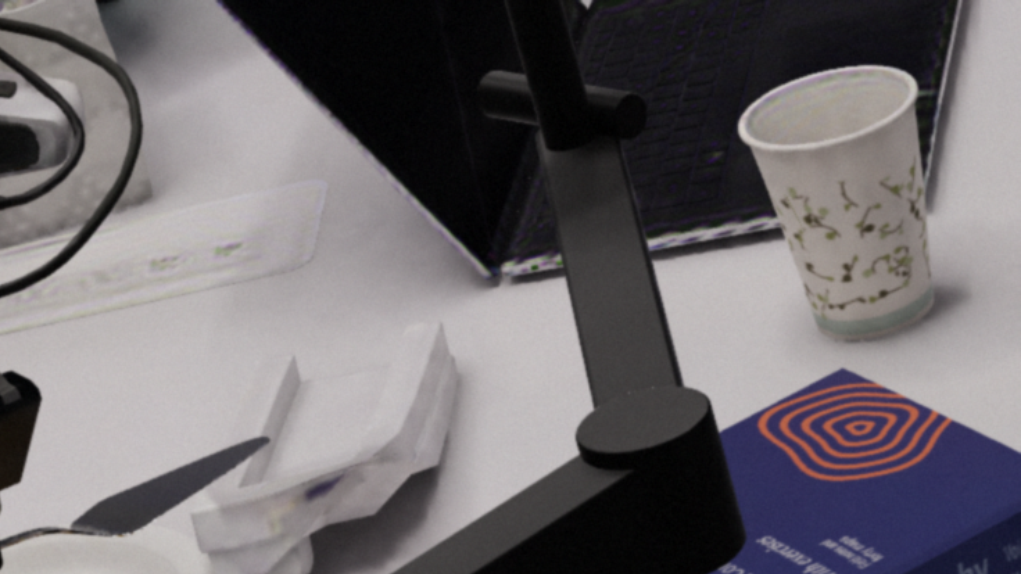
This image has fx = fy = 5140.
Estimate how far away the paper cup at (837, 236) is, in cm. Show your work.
Actual size ~ 13.4 cm
Edges: (825, 72), (845, 339)
Apparent size = sqrt((845 - 825)**2 + (339 - 72)**2) = 268 px
Depth = focal length * actual size / apparent size = 5140 * 13.4 / 268 = 257.0 cm
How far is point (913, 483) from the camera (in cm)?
229.7
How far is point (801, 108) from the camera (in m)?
2.556
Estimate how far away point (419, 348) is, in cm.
260.5
